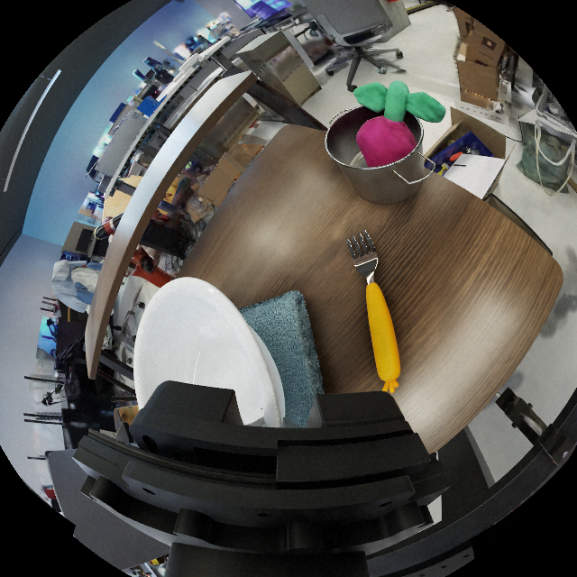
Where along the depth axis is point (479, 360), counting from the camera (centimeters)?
Point (479, 360) sits about 13.8 cm away.
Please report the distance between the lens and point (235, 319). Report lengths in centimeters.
About 13.4 cm from the camera.
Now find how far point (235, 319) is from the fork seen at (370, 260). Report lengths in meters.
Straight line: 0.140 m.
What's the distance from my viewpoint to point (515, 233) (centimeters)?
Its depth is about 13.2 cm.
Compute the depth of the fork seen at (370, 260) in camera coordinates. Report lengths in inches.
About 8.1 in.
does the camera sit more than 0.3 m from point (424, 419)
No
